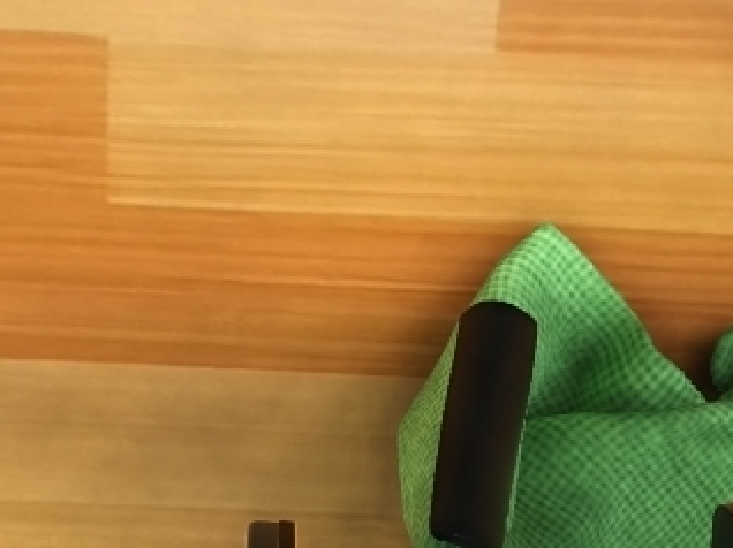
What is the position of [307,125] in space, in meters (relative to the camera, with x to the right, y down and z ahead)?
(-0.011, -0.027, 0.201)

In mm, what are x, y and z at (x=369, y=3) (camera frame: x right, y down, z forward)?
(0, -47, 198)

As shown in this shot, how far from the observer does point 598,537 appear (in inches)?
7.44

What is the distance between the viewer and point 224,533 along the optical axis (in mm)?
215

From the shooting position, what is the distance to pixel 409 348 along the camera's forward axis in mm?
210

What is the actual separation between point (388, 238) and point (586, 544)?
0.07 meters

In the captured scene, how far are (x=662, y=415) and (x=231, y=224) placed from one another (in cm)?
8.5

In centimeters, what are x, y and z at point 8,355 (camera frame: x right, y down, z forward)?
(-6.9, 1.6, 20.6)

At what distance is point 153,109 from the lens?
19.9cm

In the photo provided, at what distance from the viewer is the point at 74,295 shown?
0.20 meters

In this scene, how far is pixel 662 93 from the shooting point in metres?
0.20

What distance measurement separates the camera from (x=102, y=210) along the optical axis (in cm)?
20.2

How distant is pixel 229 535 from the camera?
0.21 metres

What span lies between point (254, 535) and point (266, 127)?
0.08 m

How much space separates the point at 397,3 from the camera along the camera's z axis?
19.8cm
